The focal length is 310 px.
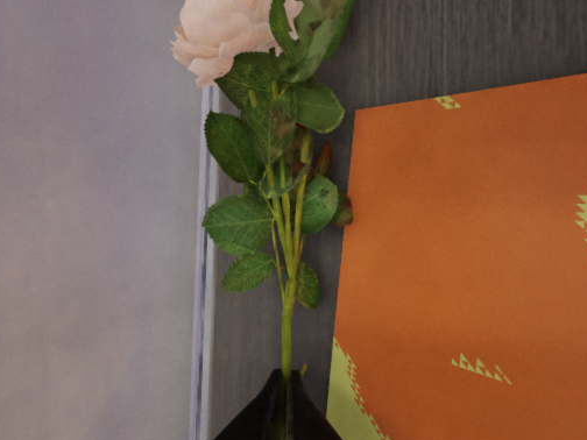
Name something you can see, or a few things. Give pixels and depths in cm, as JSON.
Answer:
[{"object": "rose stem", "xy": [254, 141], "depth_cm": 16.7}]

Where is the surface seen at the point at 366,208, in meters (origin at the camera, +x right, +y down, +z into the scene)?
(0.045, -0.007, 0.187)

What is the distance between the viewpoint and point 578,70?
0.129 metres

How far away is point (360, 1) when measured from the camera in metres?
0.199

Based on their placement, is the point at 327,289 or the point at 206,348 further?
the point at 206,348

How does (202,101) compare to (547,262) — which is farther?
(202,101)

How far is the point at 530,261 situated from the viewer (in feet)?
0.439

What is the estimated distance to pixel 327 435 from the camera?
0.123 metres

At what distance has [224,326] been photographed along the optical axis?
27.1 centimetres

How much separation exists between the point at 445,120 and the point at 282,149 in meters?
0.088

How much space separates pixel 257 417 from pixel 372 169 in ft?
0.471

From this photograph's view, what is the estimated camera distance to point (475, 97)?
152 mm

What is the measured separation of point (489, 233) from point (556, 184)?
33 millimetres

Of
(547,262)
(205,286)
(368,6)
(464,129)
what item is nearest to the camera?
(547,262)

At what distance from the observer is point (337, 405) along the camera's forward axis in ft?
0.631

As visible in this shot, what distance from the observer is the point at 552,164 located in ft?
0.429

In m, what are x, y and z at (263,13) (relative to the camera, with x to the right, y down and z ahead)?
(-0.014, -0.099, 0.148)

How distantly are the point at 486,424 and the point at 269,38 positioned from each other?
21.3 centimetres
